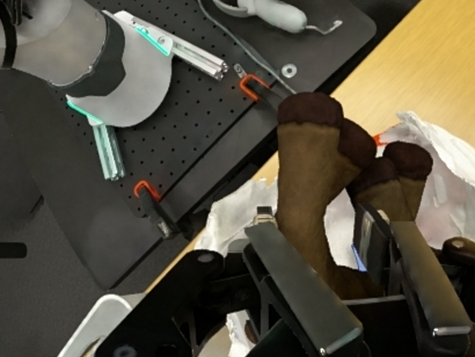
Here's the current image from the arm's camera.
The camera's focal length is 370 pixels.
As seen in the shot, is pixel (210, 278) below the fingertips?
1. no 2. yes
2
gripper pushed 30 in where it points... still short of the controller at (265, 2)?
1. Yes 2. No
2
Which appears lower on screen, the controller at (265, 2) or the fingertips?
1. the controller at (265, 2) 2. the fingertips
2
